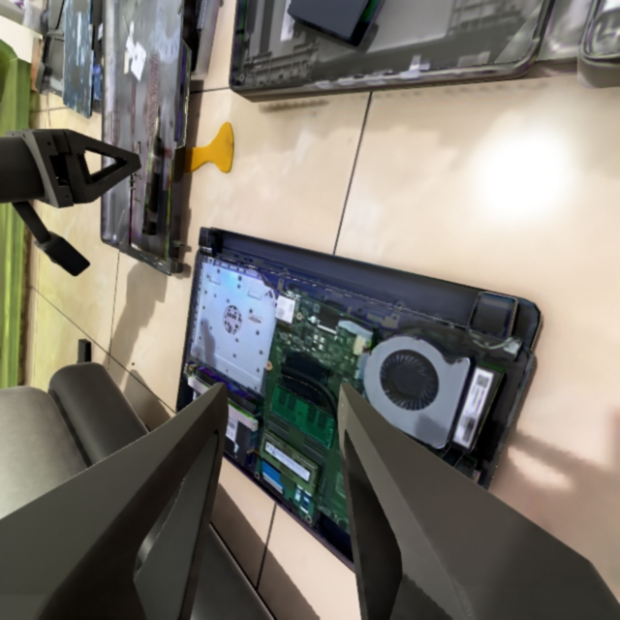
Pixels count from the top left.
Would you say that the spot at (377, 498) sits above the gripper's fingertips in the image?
No.
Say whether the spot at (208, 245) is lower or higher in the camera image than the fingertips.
The spot at (208, 245) is higher in the camera image.
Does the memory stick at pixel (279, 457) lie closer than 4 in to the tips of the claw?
no
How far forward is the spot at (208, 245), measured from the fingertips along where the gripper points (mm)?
Around 266 mm forward.
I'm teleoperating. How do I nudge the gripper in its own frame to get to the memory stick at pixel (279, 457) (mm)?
It's 14 mm to the left, 178 mm down and 124 mm forward in the gripper's frame.
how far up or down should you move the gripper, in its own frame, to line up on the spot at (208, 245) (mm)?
The gripper's vertical error to the spot at (208, 245), expressed in its own frame, is 24 mm down.
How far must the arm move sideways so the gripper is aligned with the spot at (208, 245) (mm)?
Roughly 89 mm to the left.
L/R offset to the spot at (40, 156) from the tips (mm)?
Probably 220 mm to the left.
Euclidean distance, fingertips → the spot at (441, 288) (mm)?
154 mm.
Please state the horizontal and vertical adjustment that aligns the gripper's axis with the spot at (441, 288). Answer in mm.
To line the gripper up with the spot at (441, 288) in its own frame, it should move 100 mm to the right and 11 mm down.
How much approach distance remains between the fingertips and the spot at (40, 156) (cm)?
Approximately 24.5 cm.
